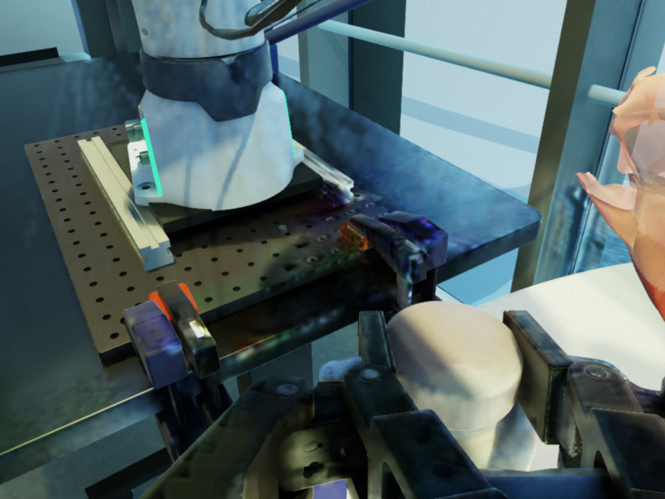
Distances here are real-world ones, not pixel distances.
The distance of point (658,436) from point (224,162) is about 17.5 inches.
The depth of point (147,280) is 18.7 inches.
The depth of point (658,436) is 3.6 inches.
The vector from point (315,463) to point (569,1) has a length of 45.4 inches.
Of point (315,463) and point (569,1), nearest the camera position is point (315,463).
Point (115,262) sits 19.7 inches from the camera.
